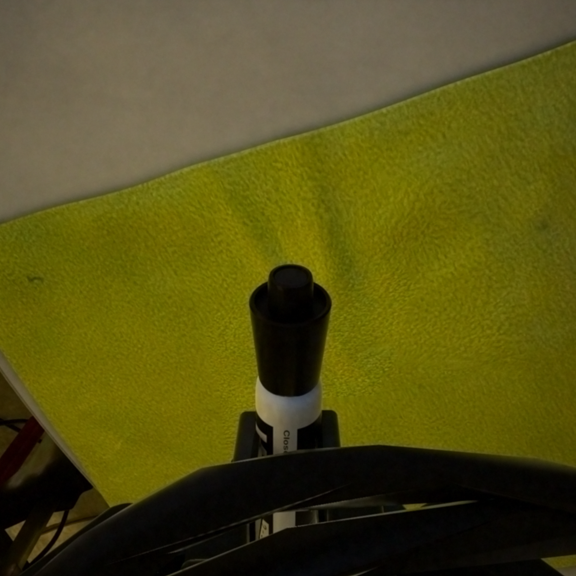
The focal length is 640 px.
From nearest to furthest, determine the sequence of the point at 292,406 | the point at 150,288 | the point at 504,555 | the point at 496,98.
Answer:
the point at 504,555, the point at 292,406, the point at 496,98, the point at 150,288

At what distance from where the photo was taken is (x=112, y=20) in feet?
0.92

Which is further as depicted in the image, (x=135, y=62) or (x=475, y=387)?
(x=475, y=387)

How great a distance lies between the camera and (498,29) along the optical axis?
10.53 inches

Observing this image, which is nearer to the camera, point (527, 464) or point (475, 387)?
point (527, 464)

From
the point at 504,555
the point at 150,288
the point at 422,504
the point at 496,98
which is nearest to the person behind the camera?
the point at 504,555

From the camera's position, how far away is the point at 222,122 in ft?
0.97

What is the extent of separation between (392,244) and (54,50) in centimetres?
18.1

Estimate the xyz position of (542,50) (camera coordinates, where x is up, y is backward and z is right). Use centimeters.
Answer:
(10.0, -27.0, 10.8)

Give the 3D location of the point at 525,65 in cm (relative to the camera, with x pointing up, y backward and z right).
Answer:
(9.4, -26.8, 10.0)

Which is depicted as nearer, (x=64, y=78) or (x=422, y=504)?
(x=64, y=78)

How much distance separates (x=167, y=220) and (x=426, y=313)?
0.462ft

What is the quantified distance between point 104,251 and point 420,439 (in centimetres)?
20.8

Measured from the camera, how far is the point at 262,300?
14.9cm

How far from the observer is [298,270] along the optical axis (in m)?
0.14

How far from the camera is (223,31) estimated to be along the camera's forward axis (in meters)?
0.28

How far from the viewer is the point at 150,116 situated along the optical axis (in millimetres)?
299

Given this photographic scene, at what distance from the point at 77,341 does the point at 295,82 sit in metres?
0.19

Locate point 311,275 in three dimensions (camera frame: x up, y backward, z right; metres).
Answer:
(0.003, -0.142, 0.005)

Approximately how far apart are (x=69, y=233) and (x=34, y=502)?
25.5cm

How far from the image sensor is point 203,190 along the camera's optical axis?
31.1cm

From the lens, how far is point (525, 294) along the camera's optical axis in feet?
1.04

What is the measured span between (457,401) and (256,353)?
0.23 m
